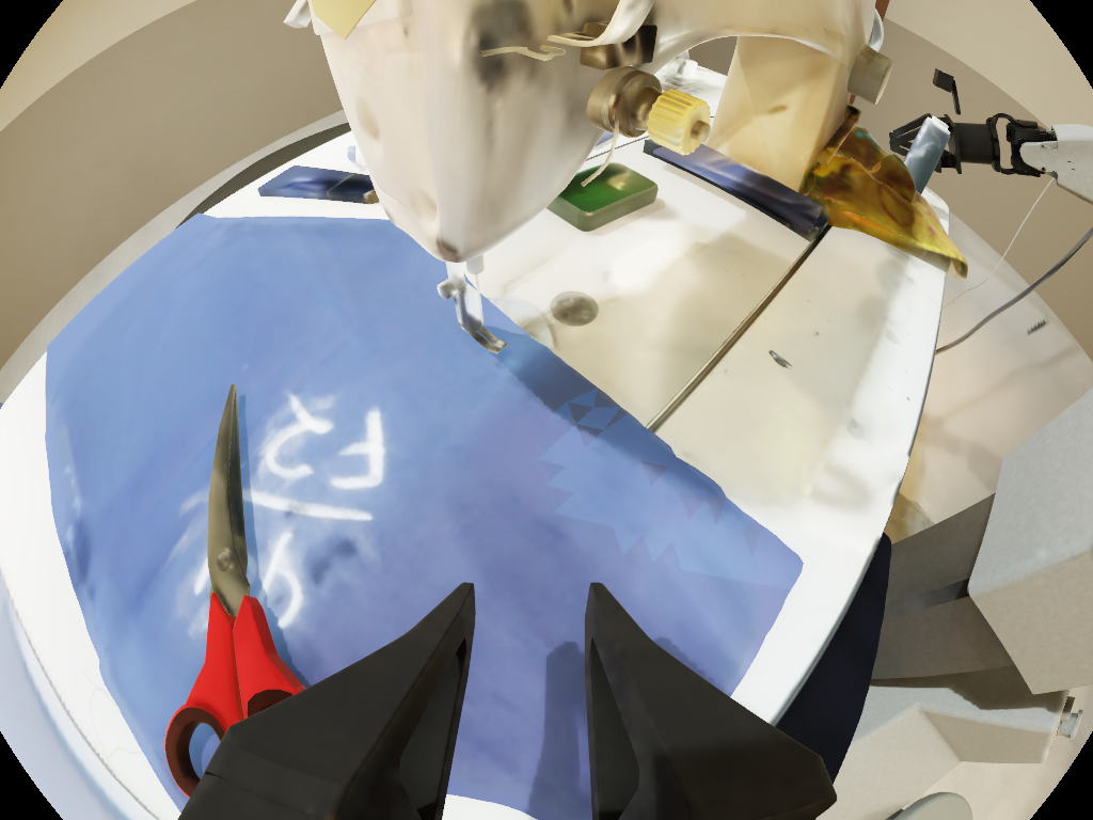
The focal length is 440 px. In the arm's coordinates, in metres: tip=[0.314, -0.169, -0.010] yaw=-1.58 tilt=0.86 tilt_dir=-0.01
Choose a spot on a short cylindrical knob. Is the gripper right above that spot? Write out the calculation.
Short cylindrical knob: at (871, 66)
Spot straight below the gripper: (531, 612)
Error right in the image: about 0.248 m
Error up in the image: about 0.343 m
Image right, in the arm's axes = (cos(yaw), sin(yaw)) = (cos(-1.58), sin(-1.58)) = (-0.009, -1.000)
Image up, in the arm's axes = (-sin(yaw), cos(yaw)) = (1.000, -0.009)
Move = error right * image right + error up * image up = 0.248 * (-0.009, -1.000) + 0.343 * (1.000, -0.009) = (0.341, -0.251) m
New position = tip + move = (0.314, -0.169) + (0.341, -0.251) = (0.655, -0.420) m
Length of the move = sqrt(0.341^2 + (-0.251)^2) = 0.423 m
Lined up (within 0.02 m)? 0.423 >= 0.02, so no
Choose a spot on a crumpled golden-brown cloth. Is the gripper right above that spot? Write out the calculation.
Crumpled golden-brown cloth: at (884, 184)
Spot straight below the gripper: (531, 612)
Error right in the image: about 0.305 m
Error up in the image: about 0.329 m
Image right, in the arm's axes = (cos(yaw), sin(yaw)) = (cos(-1.58), sin(-1.58)) = (-0.009, -1.000)
Image up, in the arm's axes = (-sin(yaw), cos(yaw)) = (1.000, -0.009)
Move = error right * image right + error up * image up = 0.305 * (-0.009, -1.000) + 0.329 * (1.000, -0.009) = (0.326, -0.308) m
New position = tip + move = (0.314, -0.169) + (0.326, -0.308) = (0.640, -0.477) m
Length of the move = sqrt(0.326^2 + (-0.308)^2) = 0.448 m
Lined up (within 0.02 m)? 0.448 >= 0.02, so no
